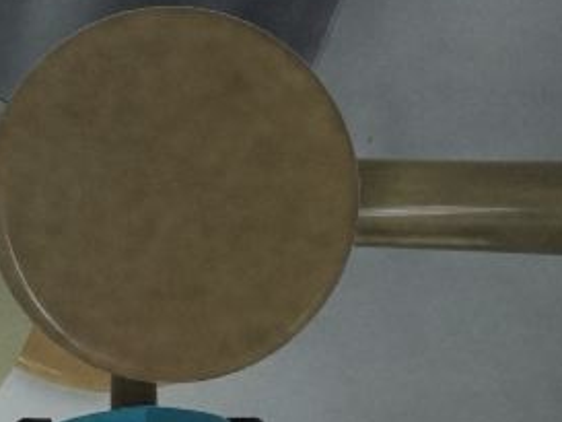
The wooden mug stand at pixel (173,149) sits 5.5 cm from the camera.
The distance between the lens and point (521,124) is 43.0 cm.
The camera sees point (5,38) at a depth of 15.6 cm.
